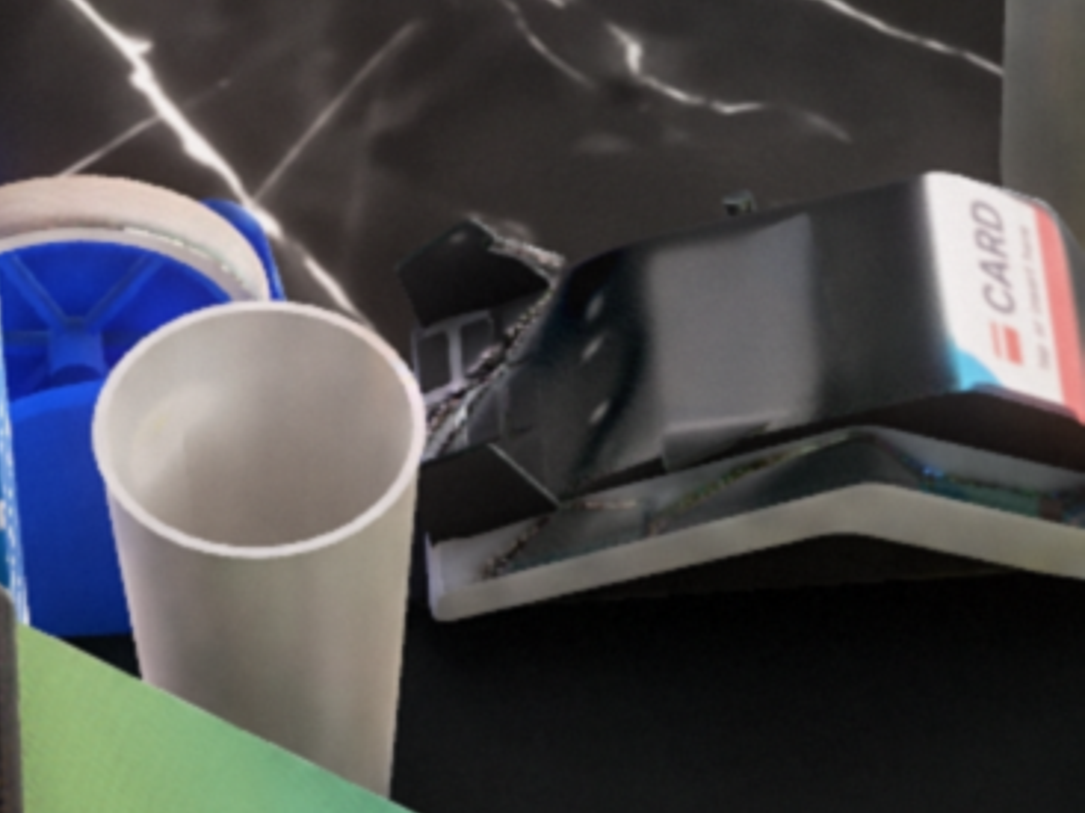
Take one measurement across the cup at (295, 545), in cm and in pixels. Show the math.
True size ~ 6.2 cm
Opposite edges: (112, 527), (410, 557)
Apparent size = sqrt((410 - 112)**2 + (557 - 527)**2) = 300 px
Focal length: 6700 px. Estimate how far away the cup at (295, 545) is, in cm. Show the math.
Distance from the camera = focal length * true size / apparent size = 6700 * 6.2 / 300 = 138.5 cm
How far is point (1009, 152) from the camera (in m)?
1.673
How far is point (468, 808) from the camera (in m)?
1.449
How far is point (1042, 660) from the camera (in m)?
1.468
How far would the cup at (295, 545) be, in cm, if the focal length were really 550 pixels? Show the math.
Distance from the camera = focal length * true size / apparent size = 550 * 6.2 / 300 = 11.4 cm
